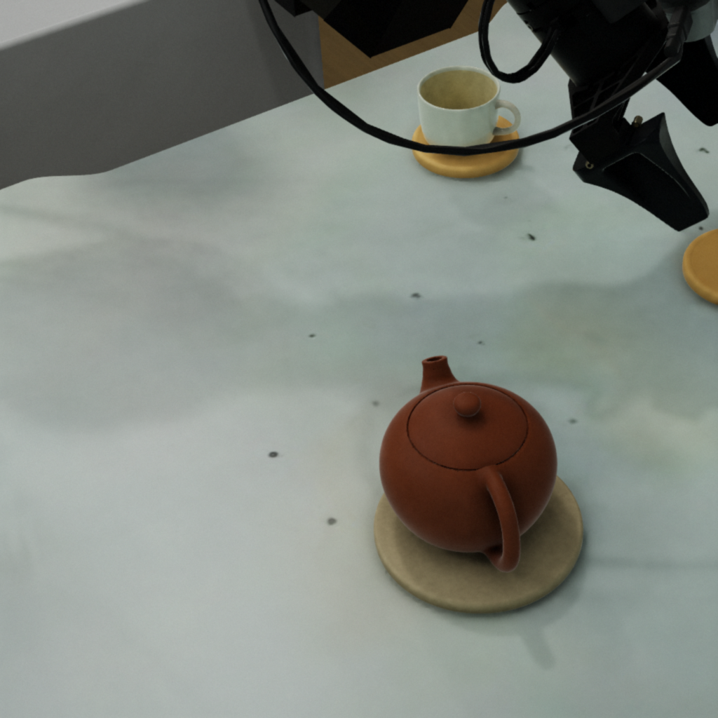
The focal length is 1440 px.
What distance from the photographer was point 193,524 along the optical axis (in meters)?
0.752

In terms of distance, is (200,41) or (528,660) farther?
(200,41)

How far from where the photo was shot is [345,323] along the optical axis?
86.1cm

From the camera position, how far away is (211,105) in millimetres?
1836

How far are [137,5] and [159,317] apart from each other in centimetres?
92.1

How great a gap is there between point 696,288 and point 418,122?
10.03 inches

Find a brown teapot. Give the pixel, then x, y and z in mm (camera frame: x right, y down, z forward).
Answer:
(433, 503), at (35, 69, 682)

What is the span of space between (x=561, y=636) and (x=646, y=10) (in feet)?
1.122

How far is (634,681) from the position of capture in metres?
0.666

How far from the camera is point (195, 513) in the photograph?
75.7 centimetres

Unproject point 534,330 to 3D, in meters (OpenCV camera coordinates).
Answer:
(0.103, -0.017, 0.847)

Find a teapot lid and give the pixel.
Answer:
[473, 419]

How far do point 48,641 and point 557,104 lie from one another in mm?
537

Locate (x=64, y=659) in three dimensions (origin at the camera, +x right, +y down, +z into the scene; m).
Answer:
(-0.142, 0.145, 0.694)

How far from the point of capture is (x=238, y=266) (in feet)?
2.974

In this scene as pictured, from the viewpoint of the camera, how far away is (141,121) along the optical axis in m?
1.793

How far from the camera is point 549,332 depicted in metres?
0.845

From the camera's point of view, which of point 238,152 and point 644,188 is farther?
point 238,152

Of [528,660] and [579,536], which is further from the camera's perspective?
[579,536]
